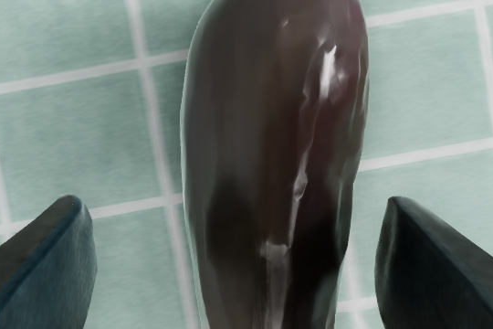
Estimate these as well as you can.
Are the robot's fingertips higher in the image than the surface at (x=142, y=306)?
Yes.
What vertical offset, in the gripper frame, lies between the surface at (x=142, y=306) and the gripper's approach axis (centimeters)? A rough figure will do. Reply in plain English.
Looks like 4 centimeters down.
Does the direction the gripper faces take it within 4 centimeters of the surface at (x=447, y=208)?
no
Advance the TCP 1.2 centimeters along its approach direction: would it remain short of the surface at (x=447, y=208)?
yes
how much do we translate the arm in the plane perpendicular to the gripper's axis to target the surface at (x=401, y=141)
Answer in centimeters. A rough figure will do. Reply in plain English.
4 centimeters to the right and 1 centimeter up should do it.
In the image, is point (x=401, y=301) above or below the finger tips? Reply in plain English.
In the image, point (x=401, y=301) is below the finger tips.
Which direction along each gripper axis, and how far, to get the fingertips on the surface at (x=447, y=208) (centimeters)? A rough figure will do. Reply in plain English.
In the gripper's own frame, the offset from the fingertips to the surface at (x=447, y=208) is 6 centimeters to the right, 1 centimeter down and 3 centimeters forward.
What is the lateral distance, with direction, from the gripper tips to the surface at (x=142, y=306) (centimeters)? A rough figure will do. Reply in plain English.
Looks like 3 centimeters to the left.
